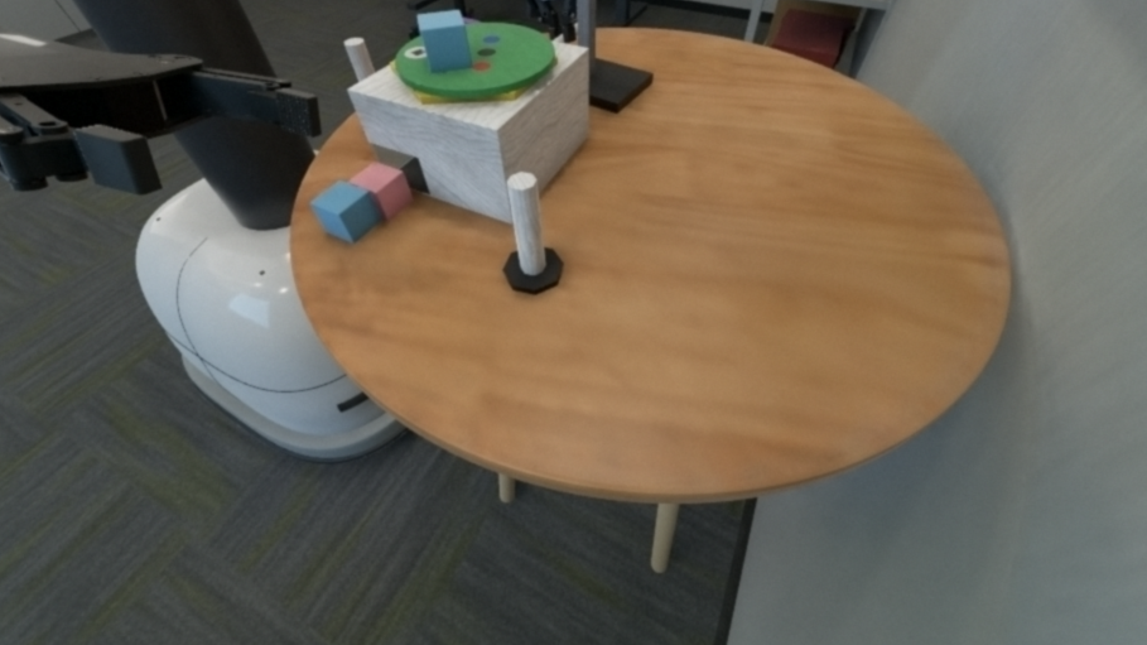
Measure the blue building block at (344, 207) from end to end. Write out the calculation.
True span ≈ 4.2 cm
Endpoints: (330, 188), (364, 234)
Apparent span = √((364 - 330)² + (234 - 188)²) = 57 px
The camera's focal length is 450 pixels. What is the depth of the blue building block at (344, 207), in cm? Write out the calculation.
Distance = focal length · true span / apparent span = 450 · 4.2 / 57 = 33.2 cm
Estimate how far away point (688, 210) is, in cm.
36.3
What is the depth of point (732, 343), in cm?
27.8
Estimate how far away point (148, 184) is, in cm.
14.9
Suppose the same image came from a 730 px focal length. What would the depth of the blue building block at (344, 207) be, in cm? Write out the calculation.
Distance = focal length · true span / apparent span = 730 · 4.2 / 57 = 53.8 cm
